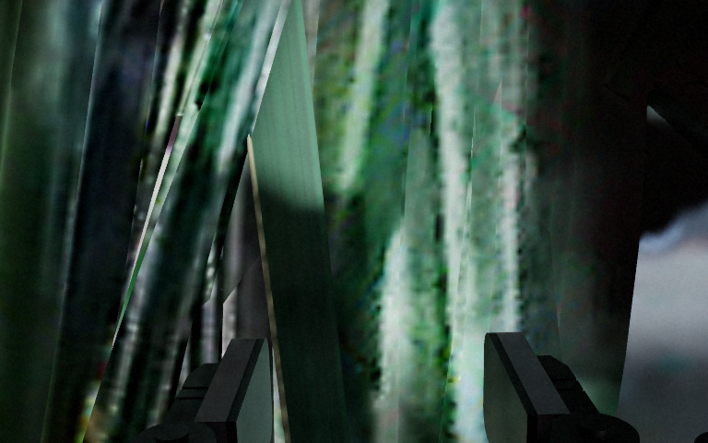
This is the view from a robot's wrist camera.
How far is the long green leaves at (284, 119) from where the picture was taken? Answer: 22.8 centimetres
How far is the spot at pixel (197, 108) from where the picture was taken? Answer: 22.4 centimetres
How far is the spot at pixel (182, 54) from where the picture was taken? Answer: 22.5 centimetres
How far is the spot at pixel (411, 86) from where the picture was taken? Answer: 24.3 centimetres
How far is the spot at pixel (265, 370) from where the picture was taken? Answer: 15.0 centimetres
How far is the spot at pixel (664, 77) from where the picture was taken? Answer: 23.6 centimetres
